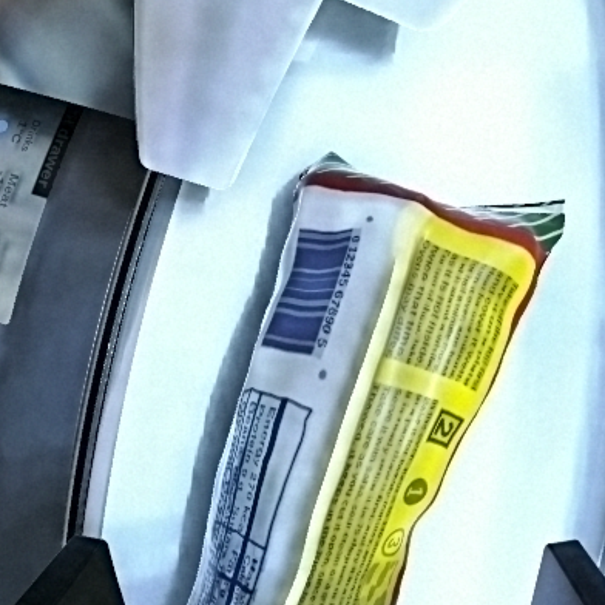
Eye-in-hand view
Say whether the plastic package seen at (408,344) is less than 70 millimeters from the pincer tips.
yes

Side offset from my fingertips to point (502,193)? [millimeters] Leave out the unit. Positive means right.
+63

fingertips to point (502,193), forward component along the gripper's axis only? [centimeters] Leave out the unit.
8.8

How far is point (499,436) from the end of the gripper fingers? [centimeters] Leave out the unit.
8.5

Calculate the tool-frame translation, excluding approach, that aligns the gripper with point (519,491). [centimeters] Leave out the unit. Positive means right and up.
[+6.7, -2.3]

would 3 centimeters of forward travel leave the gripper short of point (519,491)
yes

